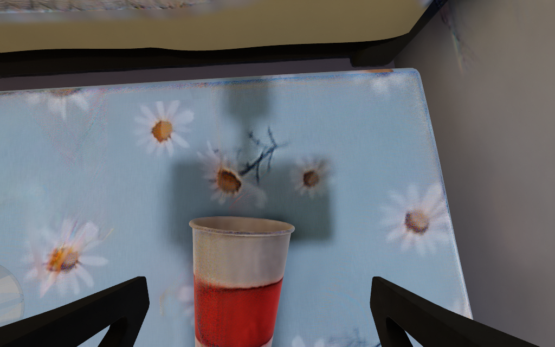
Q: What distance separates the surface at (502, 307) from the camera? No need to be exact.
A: 52 centimeters or so.
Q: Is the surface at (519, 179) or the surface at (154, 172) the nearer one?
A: The surface at (154, 172) is nearer the lens.
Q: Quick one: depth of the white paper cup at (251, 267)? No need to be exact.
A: About 16 centimeters.
